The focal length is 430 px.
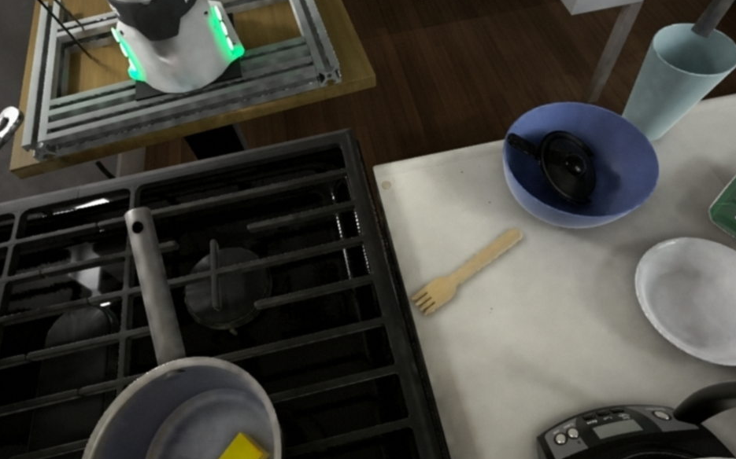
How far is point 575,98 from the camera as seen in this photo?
184.7cm

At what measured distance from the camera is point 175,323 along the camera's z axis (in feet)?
1.259

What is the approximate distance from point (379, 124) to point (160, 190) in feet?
4.411

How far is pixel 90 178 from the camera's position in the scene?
1424 mm

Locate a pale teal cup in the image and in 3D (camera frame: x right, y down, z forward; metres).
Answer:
[667,82], at (0.341, -0.168, 0.496)

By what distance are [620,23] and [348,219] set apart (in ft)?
4.974

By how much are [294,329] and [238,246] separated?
14.5cm

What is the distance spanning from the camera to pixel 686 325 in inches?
18.25

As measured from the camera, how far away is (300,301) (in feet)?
1.773

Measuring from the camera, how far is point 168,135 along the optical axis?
711 mm

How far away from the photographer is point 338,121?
187.0cm

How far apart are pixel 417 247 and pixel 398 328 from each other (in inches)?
4.60

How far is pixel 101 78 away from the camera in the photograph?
2.530 ft

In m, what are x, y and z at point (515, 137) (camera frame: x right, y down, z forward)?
(0.178, -0.111, 0.526)

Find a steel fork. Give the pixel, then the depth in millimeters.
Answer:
[704,25], 466 millimeters

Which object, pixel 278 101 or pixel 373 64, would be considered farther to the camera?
pixel 373 64

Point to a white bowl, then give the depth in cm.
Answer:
(730,324), 46.1 cm

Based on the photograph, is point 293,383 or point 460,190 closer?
point 293,383

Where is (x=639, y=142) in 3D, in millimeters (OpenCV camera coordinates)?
(324, -104, 522)

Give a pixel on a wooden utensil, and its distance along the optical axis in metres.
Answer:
[434, 289], 0.501 metres

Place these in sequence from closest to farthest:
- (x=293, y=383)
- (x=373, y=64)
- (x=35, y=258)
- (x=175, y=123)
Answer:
1. (x=293, y=383)
2. (x=35, y=258)
3. (x=175, y=123)
4. (x=373, y=64)
